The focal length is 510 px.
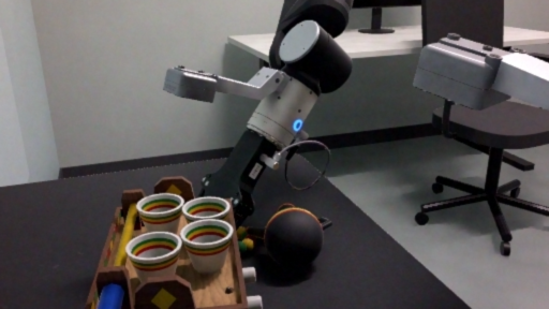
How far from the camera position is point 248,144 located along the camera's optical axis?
0.597 meters

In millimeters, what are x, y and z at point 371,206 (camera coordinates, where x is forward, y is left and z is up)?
(2402, -461, -247)

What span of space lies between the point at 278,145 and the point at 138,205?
20.9cm

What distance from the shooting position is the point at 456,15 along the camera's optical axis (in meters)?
2.148

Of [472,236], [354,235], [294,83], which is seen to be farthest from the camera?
[472,236]

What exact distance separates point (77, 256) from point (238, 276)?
319 millimetres

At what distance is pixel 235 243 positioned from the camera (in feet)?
1.357

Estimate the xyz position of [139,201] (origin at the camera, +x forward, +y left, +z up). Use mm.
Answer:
(435, 116, -40)

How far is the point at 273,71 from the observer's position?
1.886ft

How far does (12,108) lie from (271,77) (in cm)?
134.3

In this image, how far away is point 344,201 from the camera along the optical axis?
2.428 feet

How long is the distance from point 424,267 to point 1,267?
1.598 ft

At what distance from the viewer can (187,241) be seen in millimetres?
369

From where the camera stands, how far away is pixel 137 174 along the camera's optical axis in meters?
0.848

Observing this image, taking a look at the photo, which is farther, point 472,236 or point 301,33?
point 472,236

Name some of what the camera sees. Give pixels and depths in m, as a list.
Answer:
- round-bodied container (285, 233): 0.543 m
- cup (156, 207): 0.446 m

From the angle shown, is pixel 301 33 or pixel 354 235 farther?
pixel 354 235

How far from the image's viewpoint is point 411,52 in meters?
2.241
